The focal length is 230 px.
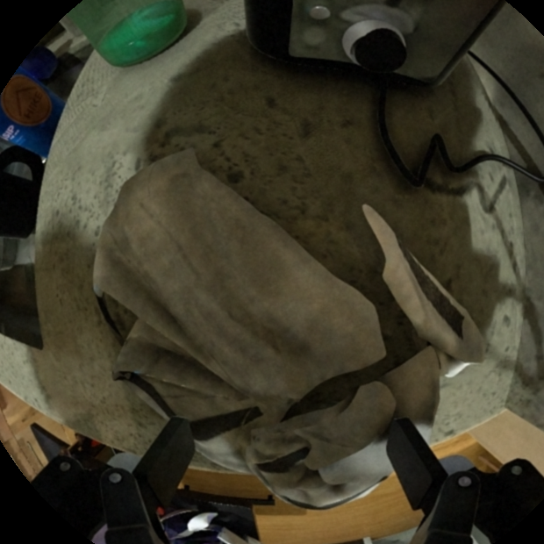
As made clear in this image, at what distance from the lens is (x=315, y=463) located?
0.072 m

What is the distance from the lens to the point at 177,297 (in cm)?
8.0

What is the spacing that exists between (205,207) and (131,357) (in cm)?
8.4

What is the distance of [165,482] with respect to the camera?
53mm

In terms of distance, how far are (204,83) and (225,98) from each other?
2.6 cm

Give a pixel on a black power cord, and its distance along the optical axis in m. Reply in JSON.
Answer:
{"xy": [437, 138], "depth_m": 0.102}

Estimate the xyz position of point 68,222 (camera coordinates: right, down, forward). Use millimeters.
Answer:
(-158, -36, 131)

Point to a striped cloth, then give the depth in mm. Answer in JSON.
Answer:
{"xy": [206, 251], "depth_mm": 77}

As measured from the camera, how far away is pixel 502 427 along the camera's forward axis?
12.1cm

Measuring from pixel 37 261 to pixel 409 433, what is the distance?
0.907 ft

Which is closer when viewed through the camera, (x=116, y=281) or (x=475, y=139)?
(x=116, y=281)

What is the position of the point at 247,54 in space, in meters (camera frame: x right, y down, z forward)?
(-0.023, -0.161, 0.122)

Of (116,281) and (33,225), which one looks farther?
(33,225)

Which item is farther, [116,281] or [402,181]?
[402,181]

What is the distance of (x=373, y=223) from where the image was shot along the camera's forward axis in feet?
0.258

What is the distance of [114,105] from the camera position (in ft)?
0.418

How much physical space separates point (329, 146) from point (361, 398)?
0.131 metres

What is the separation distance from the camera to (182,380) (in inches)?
3.92

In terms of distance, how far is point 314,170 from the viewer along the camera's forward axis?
0.123 meters
